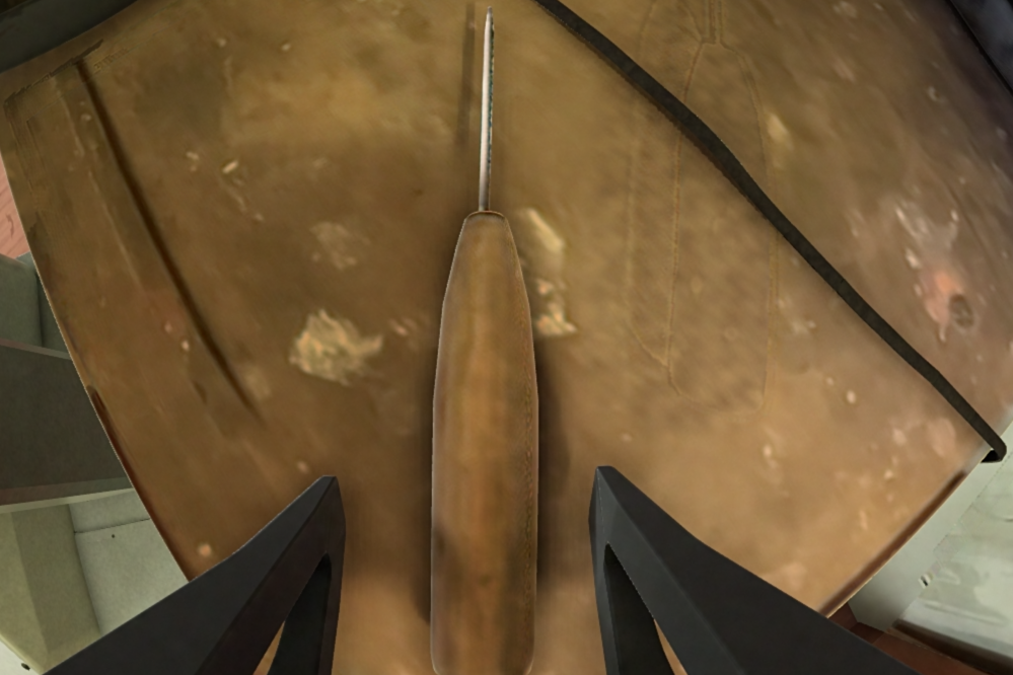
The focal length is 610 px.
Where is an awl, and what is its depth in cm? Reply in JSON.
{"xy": [476, 634], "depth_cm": 10.5}
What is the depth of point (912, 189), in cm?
13.7
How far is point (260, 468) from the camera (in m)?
0.128
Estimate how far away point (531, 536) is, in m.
0.112
